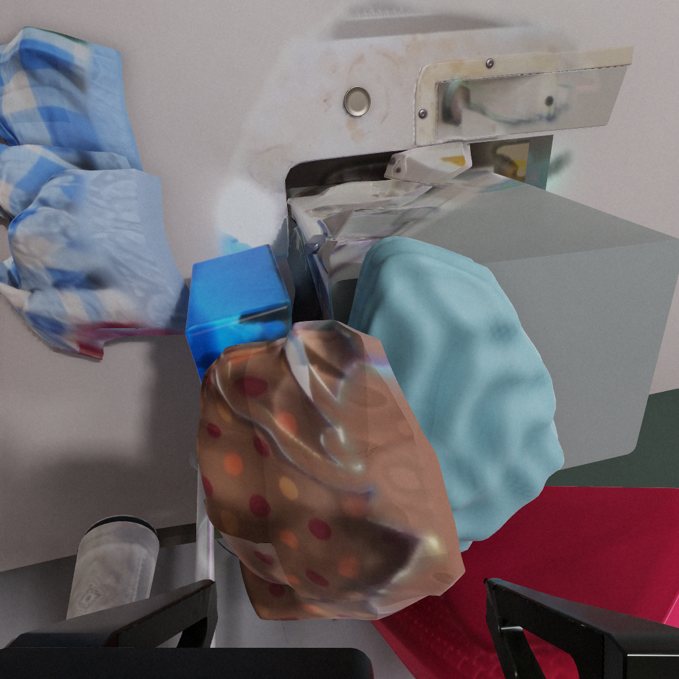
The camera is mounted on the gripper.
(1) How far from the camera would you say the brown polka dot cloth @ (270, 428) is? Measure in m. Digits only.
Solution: 0.210
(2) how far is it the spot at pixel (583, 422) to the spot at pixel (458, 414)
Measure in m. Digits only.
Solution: 0.165
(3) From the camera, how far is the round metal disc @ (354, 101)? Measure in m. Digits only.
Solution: 0.421
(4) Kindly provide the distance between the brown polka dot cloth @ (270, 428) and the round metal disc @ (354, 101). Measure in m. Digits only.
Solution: 0.327
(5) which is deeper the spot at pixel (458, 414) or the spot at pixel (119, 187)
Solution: spot at pixel (119, 187)
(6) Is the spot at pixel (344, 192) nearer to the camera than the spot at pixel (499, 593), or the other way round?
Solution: spot at pixel (499, 593)
